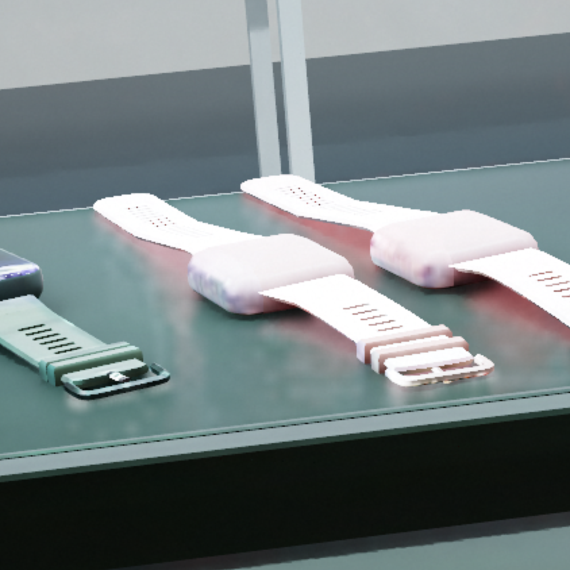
**Question:** The surface at x=151, y=485 to the pink watch at x=234, y=258, how far? Use a full sentence.
**Answer:** The surface at x=151, y=485 and the pink watch at x=234, y=258 sit about 0.196 m from each other.

**Question:** The green watch at x=0, y=296 to the surface at x=530, y=274, how far? Use a full sentence.
**Answer:** The green watch at x=0, y=296 and the surface at x=530, y=274 sit about 0.147 m from each other.

**Question:** The surface at x=524, y=203 to the surface at x=418, y=511, how far? Use a full sentence.
**Answer:** The surface at x=524, y=203 and the surface at x=418, y=511 sit about 0.285 m from each other.

**Question:** The surface at x=219, y=546 to the surface at x=566, y=162, how far? Use a full sentence.
**Answer:** The surface at x=219, y=546 and the surface at x=566, y=162 sit about 0.358 m from each other.

